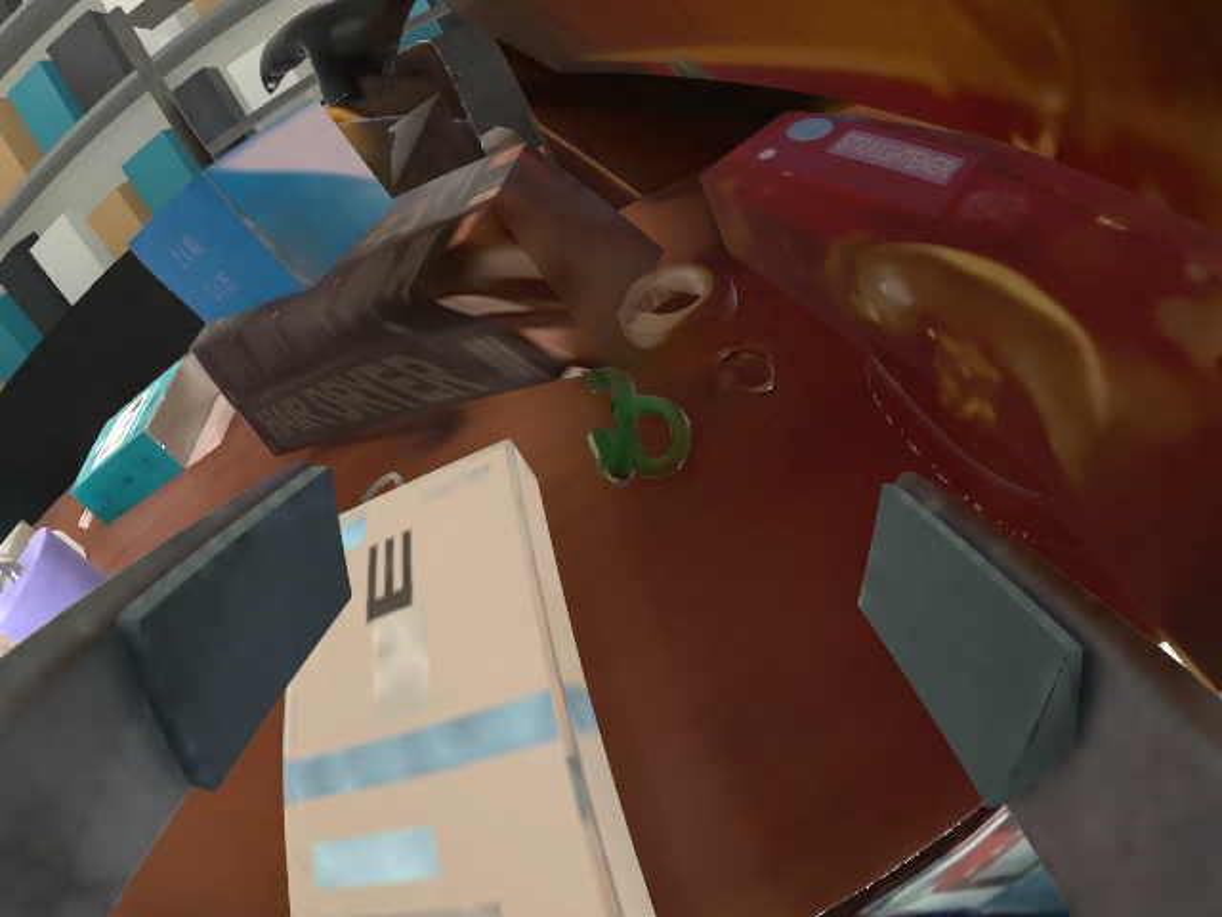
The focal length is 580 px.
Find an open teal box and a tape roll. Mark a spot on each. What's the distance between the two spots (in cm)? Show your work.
Open teal box: pixel (119, 467), depth ≈ 33.3 cm
Tape roll: pixel (697, 316), depth ≈ 23.0 cm
Difference in the image plane ≈ 41.2 cm
Depth difference = 33.3 - 23.0 = 10.3 cm
Total distance = √(difference in the image plane² + depth difference²) = √(41.2² + 10.3²) = 42.5 cm
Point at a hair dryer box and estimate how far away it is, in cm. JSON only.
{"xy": [524, 285], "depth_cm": 21.0}
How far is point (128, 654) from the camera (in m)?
0.037
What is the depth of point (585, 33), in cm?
17.8
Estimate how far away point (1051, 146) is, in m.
0.073
